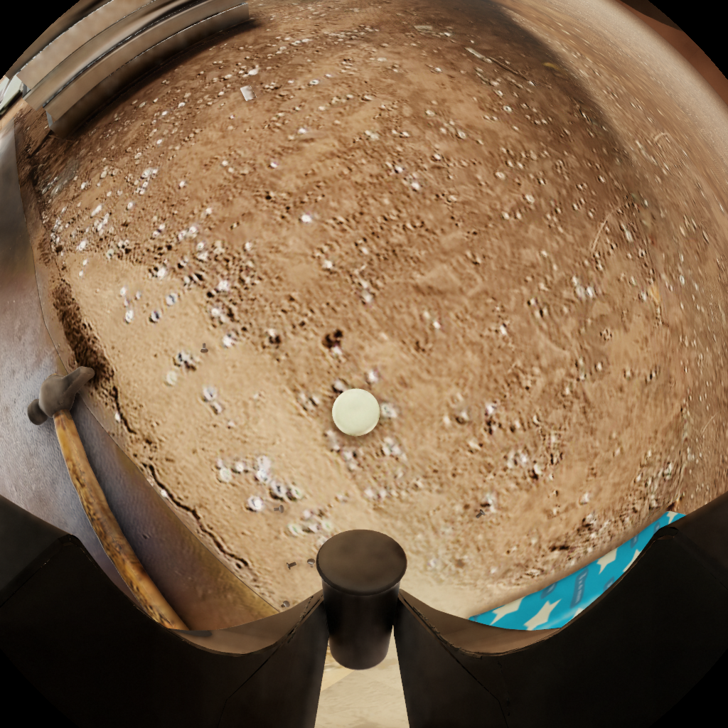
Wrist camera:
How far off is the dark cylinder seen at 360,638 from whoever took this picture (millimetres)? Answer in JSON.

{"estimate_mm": 74}

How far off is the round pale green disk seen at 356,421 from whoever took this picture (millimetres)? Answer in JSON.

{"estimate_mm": 230}

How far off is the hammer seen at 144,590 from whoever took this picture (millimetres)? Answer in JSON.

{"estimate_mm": 174}

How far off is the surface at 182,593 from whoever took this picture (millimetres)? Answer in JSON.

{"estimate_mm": 196}

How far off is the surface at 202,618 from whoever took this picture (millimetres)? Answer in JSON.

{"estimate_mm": 194}

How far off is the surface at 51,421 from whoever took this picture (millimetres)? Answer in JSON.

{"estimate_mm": 204}

